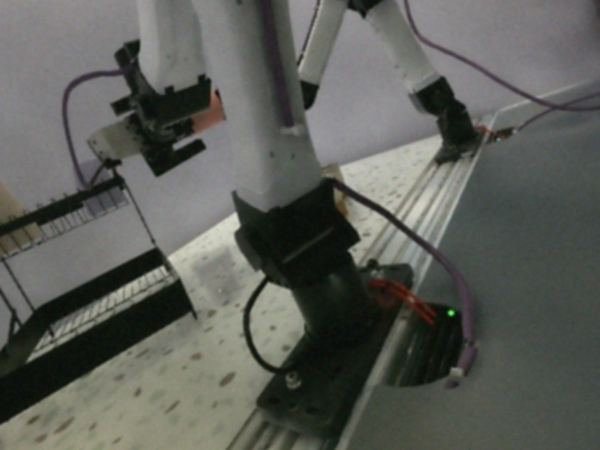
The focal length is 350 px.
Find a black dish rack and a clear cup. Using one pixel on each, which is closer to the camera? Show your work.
Black dish rack: pixel (13, 396), depth ≈ 40.8 cm
Clear cup: pixel (220, 278), depth ≈ 49.7 cm
Compare the depths: 40.8 < 49.7
Closer to the camera: black dish rack
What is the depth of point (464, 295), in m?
0.27
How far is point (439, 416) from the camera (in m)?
0.20
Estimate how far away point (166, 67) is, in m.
0.34
